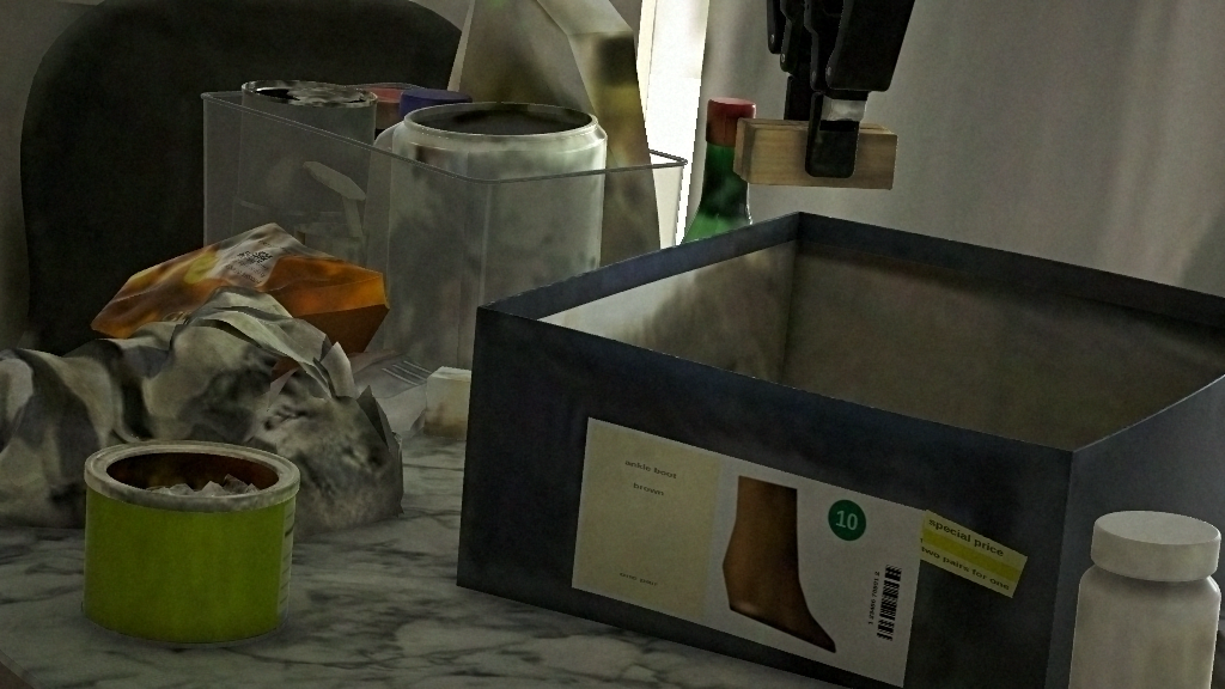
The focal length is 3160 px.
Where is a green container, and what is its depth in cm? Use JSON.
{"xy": [199, 589], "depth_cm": 123.5}
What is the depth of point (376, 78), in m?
2.735
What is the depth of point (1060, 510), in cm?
120.4
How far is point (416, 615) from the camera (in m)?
1.305
